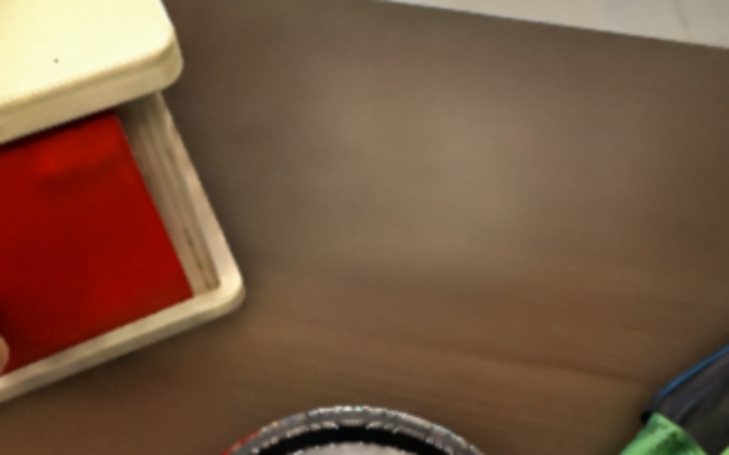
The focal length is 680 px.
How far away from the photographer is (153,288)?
7.76 inches

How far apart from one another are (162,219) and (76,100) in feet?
0.175

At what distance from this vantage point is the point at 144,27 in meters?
0.134

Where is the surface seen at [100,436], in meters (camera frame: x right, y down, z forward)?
(-0.079, 0.063, 0.195)

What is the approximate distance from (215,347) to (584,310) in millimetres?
119

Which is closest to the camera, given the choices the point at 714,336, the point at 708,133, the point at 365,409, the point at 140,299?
the point at 365,409

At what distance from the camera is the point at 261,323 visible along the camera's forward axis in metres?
0.218

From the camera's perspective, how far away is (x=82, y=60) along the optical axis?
0.129 meters

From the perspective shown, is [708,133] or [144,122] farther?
[708,133]

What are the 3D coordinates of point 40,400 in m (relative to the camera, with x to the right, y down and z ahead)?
(-0.100, 0.054, 0.201)

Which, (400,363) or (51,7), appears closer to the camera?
(51,7)

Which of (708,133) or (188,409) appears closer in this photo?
(188,409)

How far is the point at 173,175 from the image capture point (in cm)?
16.7

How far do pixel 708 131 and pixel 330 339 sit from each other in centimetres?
16.5

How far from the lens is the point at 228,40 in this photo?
0.296 meters

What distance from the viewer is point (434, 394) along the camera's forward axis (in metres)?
0.206

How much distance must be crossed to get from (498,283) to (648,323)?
48mm

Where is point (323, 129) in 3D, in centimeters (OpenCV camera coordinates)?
(-1.6, -3.8, 26.7)

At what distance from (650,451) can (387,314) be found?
0.277ft

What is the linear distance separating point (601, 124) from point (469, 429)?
0.134 m

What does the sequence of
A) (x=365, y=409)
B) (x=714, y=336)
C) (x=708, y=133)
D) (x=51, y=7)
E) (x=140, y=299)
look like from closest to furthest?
(x=51, y=7), (x=365, y=409), (x=140, y=299), (x=714, y=336), (x=708, y=133)

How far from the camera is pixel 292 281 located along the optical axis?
0.228 m

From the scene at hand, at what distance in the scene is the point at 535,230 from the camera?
24.1 centimetres
